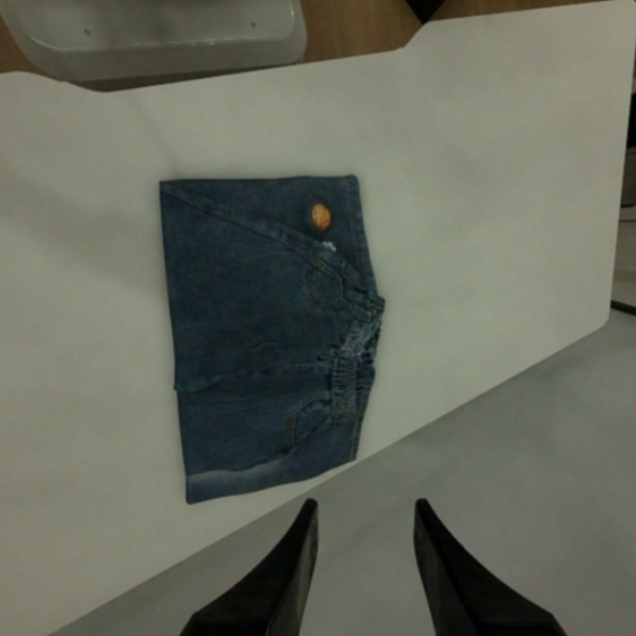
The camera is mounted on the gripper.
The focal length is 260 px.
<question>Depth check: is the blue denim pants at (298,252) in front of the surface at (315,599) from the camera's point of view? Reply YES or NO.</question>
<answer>YES.</answer>
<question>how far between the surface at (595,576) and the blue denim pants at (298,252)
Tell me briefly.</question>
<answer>I get 52.3 cm.</answer>
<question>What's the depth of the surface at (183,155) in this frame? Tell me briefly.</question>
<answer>I'd say 29.1 cm.</answer>
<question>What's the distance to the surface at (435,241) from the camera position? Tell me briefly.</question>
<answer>Looks like 36.7 cm.</answer>
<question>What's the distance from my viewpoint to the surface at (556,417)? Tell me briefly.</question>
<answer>About 43.6 cm from the camera.</answer>
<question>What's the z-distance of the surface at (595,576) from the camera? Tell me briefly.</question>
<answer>That's 27.6 cm.</answer>
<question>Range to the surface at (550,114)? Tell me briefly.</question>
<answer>Looks like 32.5 cm.</answer>
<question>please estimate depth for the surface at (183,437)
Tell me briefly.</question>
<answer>I'd say 38.2 cm.</answer>
